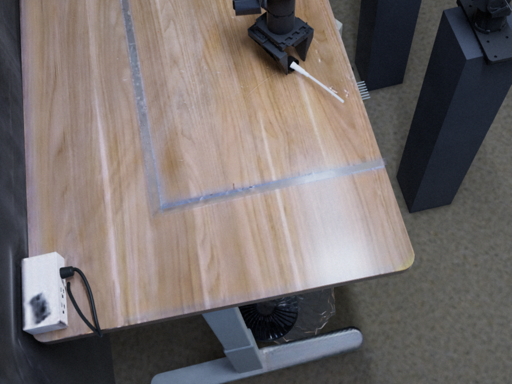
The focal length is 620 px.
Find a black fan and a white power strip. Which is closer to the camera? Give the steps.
Black fan: at (263, 329), depth: about 189.6 cm
White power strip: at (47, 274), depth: about 117.7 cm
Compare the depths: 117.7 < 189.6
Closer to the camera: white power strip
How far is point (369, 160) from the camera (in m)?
1.25
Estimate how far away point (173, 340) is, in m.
2.01
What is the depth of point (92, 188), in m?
1.30
